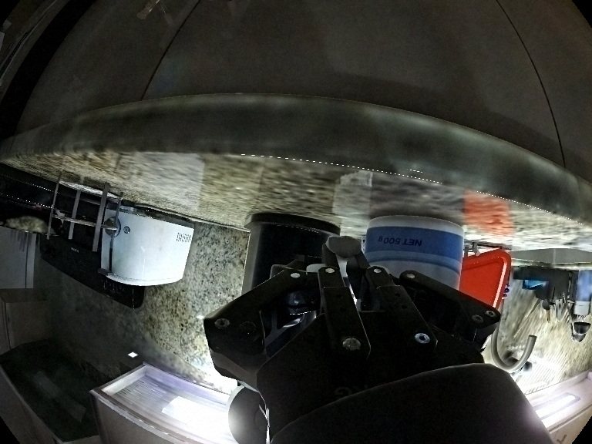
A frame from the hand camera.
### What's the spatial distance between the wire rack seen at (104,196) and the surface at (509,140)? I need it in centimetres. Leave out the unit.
45

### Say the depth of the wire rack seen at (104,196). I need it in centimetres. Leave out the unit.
26

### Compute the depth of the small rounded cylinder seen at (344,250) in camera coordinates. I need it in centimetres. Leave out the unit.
15

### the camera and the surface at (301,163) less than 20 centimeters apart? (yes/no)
yes

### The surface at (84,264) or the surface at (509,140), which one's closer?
surface at (509,140)

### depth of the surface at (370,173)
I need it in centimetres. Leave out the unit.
12

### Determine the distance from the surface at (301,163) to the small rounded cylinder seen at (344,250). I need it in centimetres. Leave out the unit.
6

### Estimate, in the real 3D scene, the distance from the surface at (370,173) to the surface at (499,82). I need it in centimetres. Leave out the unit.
18

